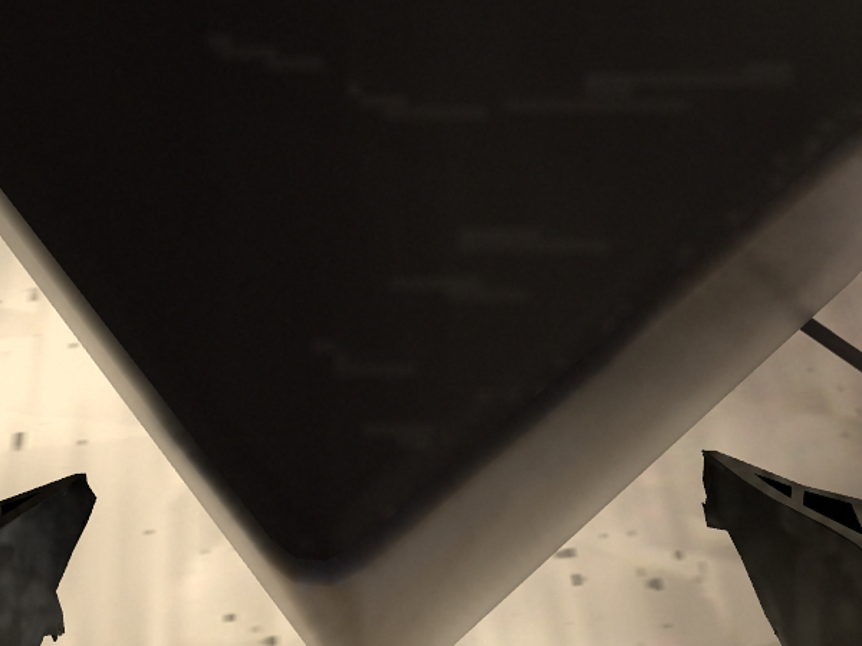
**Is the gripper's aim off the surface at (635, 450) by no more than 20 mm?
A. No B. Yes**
A

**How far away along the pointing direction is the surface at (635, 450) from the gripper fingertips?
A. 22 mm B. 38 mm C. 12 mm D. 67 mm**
B

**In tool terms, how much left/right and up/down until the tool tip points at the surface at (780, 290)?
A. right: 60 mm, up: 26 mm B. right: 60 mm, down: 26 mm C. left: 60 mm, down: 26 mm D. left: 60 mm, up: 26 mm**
A

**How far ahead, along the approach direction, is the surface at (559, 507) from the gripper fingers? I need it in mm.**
19 mm

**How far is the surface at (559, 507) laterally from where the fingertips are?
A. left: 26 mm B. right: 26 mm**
B

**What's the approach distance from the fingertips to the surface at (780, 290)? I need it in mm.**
25 mm

